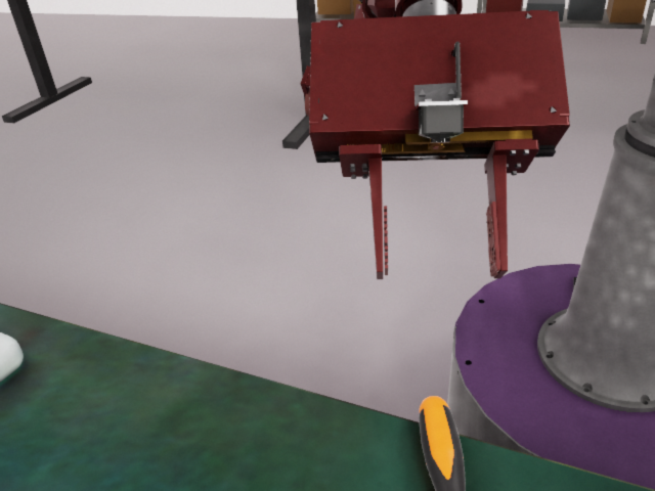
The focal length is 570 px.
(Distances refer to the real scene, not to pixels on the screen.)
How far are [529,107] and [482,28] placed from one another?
6.4 centimetres

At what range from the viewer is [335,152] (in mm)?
389

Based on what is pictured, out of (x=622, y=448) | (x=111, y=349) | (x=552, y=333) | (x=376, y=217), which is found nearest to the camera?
(x=376, y=217)

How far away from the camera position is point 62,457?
38.1 centimetres

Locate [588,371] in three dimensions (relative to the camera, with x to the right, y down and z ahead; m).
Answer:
(0.437, 0.211, 0.957)

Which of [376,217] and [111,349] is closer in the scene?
[376,217]

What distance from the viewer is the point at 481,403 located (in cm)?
95.8

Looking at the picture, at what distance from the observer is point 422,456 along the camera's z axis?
1.202 feet

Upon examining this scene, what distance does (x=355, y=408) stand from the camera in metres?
0.401

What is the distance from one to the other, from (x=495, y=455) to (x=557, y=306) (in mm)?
859

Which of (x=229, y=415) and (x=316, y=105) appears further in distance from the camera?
(x=229, y=415)

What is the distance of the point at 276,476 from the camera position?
0.361 metres

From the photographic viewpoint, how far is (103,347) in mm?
467

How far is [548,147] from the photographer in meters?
0.376

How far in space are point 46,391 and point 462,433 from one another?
80.3cm

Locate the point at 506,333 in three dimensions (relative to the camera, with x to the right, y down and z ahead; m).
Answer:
(0.340, 0.169, 1.090)

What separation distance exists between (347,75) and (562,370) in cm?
80.1

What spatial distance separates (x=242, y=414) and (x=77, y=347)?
16.4 cm

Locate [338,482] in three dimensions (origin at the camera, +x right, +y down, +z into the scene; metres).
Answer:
(0.007, 0.147, 0.355)

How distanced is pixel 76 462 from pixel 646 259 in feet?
2.542

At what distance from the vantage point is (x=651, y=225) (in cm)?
79.4

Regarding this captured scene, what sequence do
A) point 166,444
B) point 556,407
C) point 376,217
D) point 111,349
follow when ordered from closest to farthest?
point 376,217 → point 166,444 → point 111,349 → point 556,407

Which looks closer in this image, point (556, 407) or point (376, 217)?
point (376, 217)
